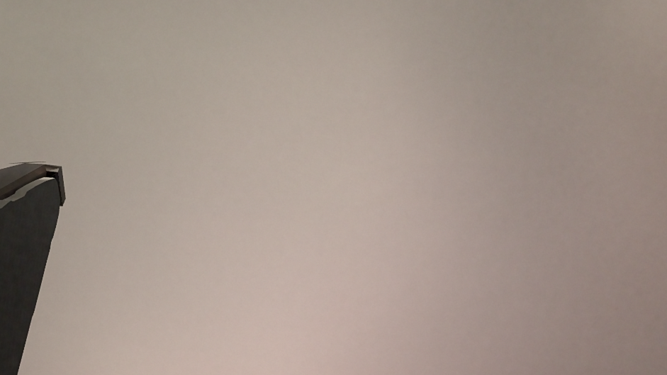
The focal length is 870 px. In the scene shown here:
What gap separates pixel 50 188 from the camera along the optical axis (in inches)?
4.14

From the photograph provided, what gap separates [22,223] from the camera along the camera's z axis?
9.6cm

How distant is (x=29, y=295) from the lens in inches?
3.94

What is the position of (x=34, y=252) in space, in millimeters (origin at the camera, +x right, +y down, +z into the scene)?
(-35, 8, 101)

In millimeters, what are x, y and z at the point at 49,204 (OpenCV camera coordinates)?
(-34, 2, 105)

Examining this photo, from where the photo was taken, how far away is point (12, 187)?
96mm

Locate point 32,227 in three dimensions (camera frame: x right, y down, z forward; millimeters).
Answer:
(-34, 5, 99)

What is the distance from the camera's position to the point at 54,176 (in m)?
0.11

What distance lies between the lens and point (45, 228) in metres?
0.10

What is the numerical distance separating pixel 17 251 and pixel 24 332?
0.034ft

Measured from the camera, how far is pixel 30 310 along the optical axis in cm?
10.1

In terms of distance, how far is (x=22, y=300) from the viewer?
98mm

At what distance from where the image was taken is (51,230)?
10.7cm
